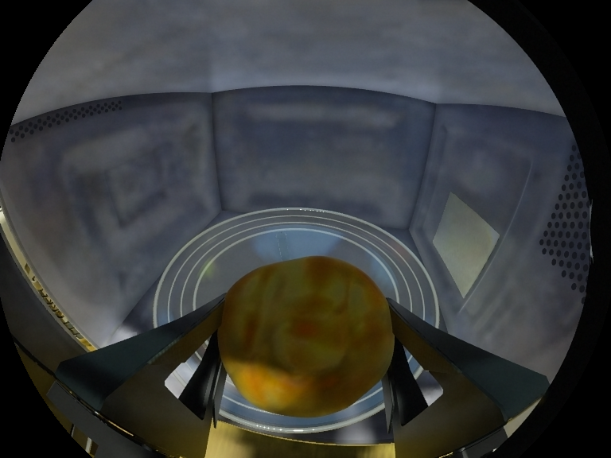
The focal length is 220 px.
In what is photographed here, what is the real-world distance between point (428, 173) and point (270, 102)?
202mm

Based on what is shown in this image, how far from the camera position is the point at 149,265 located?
169 millimetres

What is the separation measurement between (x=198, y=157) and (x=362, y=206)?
21.8 cm

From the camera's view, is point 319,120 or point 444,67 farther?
point 319,120

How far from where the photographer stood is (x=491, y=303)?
94 millimetres

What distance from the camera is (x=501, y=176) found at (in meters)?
0.100

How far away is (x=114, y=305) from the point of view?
0.391 ft

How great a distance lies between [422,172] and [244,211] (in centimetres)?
24.6

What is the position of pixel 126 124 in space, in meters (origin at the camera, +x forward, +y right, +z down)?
(0.113, -0.140, -0.082)

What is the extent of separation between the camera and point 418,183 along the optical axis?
240 millimetres

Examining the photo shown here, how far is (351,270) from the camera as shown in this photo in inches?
3.31

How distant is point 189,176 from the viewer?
0.760ft

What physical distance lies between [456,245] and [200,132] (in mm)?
295

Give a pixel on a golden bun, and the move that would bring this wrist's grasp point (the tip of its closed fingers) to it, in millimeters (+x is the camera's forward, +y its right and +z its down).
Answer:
(299, 327), offset (-30, -2, -5)

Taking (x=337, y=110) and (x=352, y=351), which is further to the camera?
(x=337, y=110)

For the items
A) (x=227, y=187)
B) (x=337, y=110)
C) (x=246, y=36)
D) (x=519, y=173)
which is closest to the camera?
(x=246, y=36)

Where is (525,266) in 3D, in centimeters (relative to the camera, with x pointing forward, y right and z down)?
(7.1, 11.7, 2.0)

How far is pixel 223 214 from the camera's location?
0.296 metres
